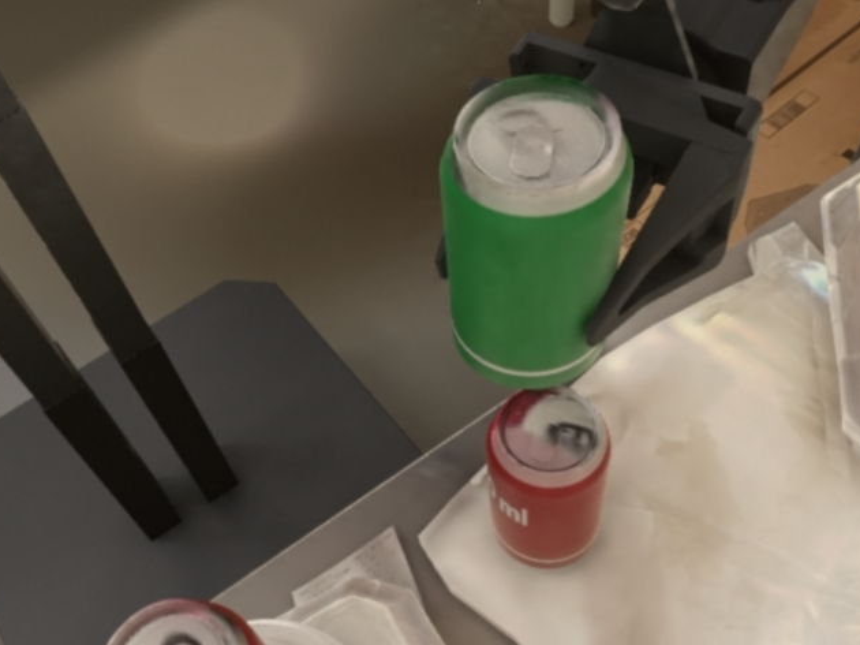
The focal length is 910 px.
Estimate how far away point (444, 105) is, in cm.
202.3
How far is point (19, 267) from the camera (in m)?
1.966
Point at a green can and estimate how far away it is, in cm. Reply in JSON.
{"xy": [528, 275], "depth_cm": 31.4}
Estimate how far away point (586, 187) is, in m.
0.290
